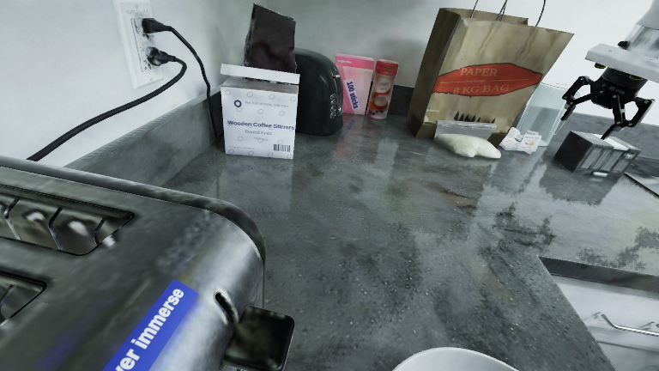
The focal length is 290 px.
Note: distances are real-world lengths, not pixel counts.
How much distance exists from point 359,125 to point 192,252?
2.511ft

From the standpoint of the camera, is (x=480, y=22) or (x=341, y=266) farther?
(x=480, y=22)

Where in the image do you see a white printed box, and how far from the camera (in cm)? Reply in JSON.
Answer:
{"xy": [247, 112], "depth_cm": 56.1}

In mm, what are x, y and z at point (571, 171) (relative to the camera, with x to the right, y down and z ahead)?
(649, -38, 765)

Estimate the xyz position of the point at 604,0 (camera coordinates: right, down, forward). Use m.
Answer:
(0.767, -0.516, 0.797)

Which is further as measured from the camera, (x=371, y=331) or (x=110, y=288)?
(x=371, y=331)

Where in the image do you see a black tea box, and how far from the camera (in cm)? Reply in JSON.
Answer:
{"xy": [595, 155], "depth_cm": 73.4}

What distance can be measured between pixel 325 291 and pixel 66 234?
0.836ft

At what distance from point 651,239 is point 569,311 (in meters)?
0.35

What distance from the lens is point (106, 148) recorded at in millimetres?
372

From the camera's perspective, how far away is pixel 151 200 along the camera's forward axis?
16.6cm

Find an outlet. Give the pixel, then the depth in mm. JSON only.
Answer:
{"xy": [132, 50], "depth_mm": 399}

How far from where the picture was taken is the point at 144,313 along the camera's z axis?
0.369ft

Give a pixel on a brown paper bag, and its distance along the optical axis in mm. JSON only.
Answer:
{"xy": [498, 49], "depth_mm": 678}

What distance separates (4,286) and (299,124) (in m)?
0.64

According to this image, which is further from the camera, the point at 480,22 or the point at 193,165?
the point at 480,22

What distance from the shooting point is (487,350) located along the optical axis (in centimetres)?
31.3

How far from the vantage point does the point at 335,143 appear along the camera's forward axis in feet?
2.38

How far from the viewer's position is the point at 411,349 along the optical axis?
0.30 m

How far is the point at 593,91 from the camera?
2.117 ft

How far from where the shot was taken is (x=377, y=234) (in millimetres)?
453
